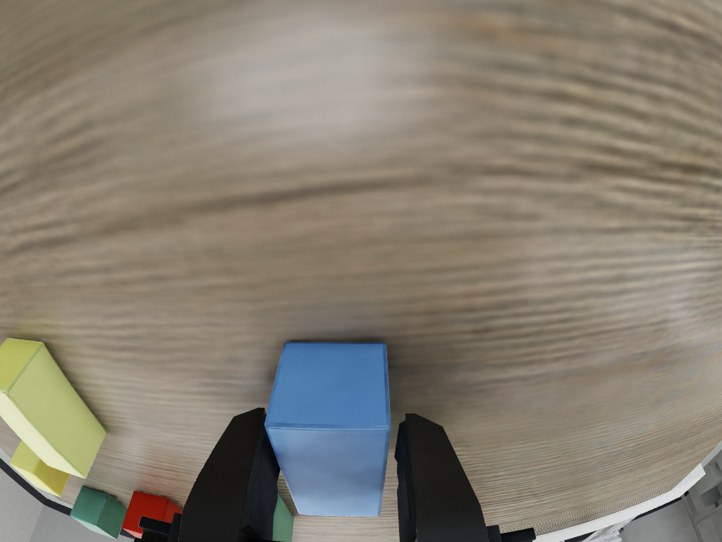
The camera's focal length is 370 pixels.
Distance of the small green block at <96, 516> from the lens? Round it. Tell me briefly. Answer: The small green block at <96, 516> is at a depth of 7 inches.
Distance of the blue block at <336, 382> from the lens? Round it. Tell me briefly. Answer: The blue block at <336, 382> is at a depth of 3 inches.
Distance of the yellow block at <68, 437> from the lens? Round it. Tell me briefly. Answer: The yellow block at <68, 437> is at a depth of 4 inches.
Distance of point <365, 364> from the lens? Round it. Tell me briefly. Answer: Point <365, 364> is at a depth of 4 inches.
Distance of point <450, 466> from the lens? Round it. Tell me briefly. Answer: Point <450, 466> is at a depth of 3 inches.
